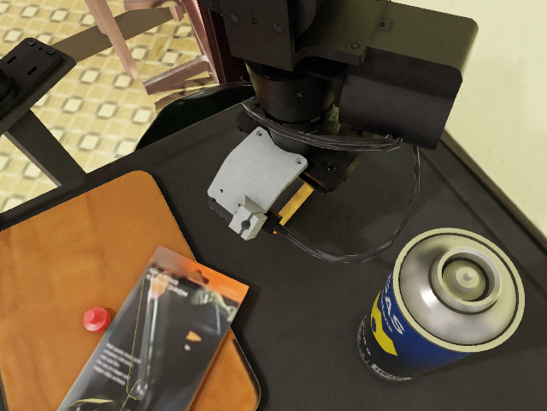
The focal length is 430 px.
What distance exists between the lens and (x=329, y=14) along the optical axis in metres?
0.226

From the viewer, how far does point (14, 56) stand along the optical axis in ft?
1.882

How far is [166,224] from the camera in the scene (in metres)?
0.446

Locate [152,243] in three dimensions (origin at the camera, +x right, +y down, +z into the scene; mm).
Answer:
(-124, 39, 437)

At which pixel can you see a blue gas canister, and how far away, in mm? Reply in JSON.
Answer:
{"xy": [482, 300], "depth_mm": 209}

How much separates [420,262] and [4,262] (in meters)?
0.413

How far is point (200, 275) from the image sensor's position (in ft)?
1.360

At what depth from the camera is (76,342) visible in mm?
397

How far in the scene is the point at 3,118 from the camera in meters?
0.538

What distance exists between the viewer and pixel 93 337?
39.8 cm

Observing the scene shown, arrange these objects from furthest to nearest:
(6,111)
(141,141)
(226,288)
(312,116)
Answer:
(141,141), (6,111), (226,288), (312,116)

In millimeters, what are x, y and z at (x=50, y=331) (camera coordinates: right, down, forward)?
(-210, 119, 403)

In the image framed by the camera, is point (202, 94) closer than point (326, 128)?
No

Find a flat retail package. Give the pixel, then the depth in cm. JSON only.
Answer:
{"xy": [148, 375], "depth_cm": 37.0}

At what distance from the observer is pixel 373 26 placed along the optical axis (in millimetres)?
219

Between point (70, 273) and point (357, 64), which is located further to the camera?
point (70, 273)

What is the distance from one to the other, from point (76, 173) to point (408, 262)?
62.8 cm

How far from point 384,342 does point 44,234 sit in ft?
1.178

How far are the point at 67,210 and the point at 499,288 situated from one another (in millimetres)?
418
